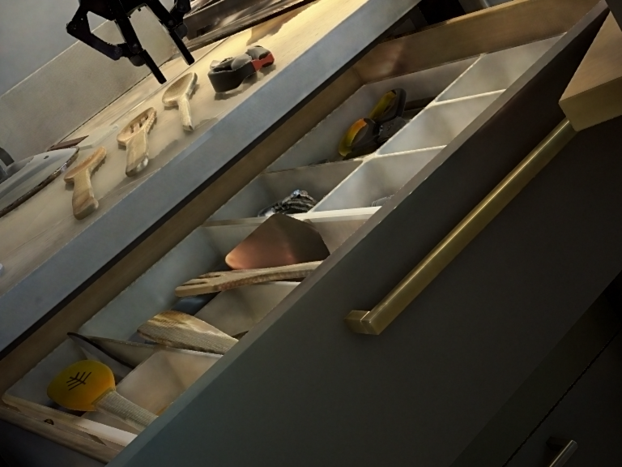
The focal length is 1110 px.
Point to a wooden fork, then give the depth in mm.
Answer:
(237,278), 958 mm

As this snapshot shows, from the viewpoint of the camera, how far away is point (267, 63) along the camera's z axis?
1134 mm

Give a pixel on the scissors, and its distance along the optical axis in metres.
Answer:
(395, 112), 1.218 metres

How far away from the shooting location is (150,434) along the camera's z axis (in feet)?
2.067

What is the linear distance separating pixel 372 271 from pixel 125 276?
54.4 centimetres

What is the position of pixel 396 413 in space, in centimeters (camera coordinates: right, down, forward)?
(5.5, 11.5, 71.2)

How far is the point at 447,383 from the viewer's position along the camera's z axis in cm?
73.4

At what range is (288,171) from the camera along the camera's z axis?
121.0 cm

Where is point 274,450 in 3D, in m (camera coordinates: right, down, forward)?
(-0.022, 0.129, 0.665)

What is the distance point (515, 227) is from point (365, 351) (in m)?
0.148

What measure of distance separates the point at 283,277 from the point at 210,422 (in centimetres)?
29.6

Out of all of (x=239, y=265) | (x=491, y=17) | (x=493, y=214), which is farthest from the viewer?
(x=491, y=17)

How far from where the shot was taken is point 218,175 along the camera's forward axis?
1110 mm

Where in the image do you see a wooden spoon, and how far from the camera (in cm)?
(181, 97), 126.0 cm

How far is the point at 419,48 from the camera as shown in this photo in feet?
4.065

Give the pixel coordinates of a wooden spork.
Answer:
(84, 171)

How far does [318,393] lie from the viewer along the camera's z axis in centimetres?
68.2

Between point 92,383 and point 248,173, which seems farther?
point 248,173

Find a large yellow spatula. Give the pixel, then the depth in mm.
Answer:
(92, 375), 955 mm

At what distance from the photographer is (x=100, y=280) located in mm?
1179

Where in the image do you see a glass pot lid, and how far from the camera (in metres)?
(29, 173), 1.362 metres

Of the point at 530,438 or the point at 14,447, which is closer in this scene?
the point at 14,447

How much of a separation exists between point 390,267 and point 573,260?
161 mm
